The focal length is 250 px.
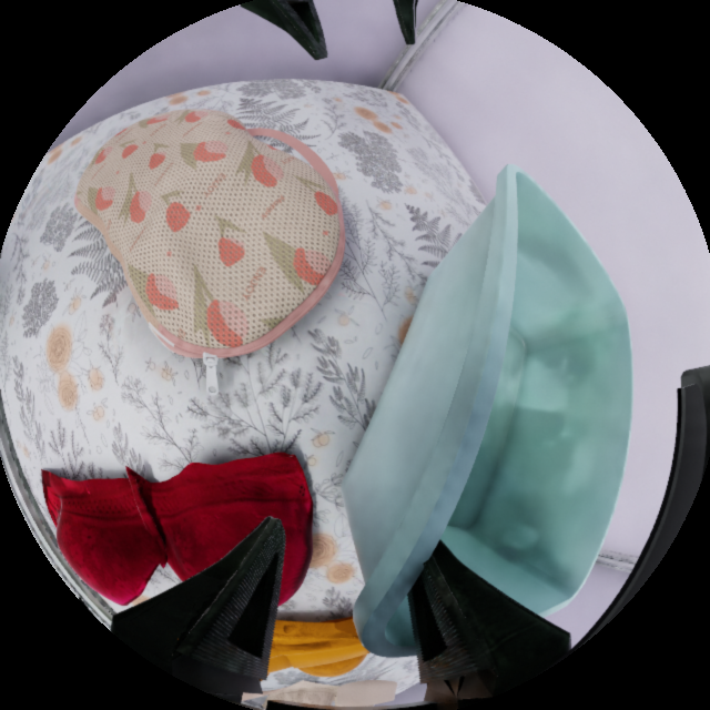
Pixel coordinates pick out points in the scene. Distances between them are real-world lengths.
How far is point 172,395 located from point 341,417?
0.134 meters

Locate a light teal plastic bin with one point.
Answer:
(514, 448)

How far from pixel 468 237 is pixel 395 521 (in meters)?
0.187

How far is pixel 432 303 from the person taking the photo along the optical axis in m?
0.189

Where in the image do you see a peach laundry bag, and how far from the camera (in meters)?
[168, 193], 0.114 meters

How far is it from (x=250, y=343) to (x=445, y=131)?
0.516 m

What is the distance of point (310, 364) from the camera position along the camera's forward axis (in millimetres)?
197

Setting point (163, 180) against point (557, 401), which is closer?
point (163, 180)

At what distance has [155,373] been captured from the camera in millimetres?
149

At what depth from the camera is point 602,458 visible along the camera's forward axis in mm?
130

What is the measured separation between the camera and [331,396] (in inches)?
7.86

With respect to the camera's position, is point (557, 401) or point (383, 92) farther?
point (383, 92)

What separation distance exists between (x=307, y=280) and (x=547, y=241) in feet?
0.655

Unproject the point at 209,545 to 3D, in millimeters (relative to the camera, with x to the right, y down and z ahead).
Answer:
(-95, 123, 113)

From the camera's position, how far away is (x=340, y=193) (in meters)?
0.228

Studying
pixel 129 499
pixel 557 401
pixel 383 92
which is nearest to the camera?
pixel 129 499

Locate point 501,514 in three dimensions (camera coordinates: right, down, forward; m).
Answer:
(0.151, 0.163, 0.194)

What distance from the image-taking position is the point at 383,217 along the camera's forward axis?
0.799 ft

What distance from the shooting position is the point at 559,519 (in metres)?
0.137
